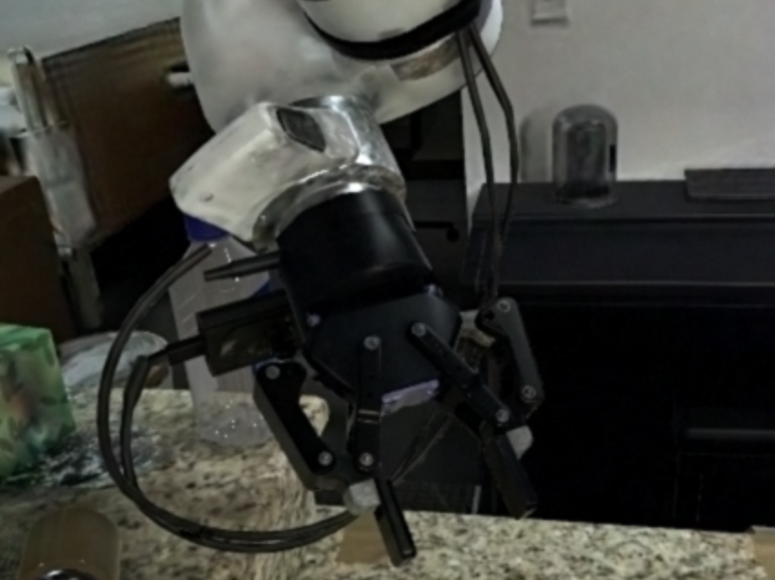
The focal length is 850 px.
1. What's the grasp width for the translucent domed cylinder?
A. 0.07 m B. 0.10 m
B. 0.10 m
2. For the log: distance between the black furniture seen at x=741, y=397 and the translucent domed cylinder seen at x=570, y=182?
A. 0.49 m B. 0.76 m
A. 0.49 m
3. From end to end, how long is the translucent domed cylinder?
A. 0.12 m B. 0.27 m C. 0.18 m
C. 0.18 m
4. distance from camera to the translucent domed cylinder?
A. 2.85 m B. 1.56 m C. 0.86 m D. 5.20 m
B. 1.56 m
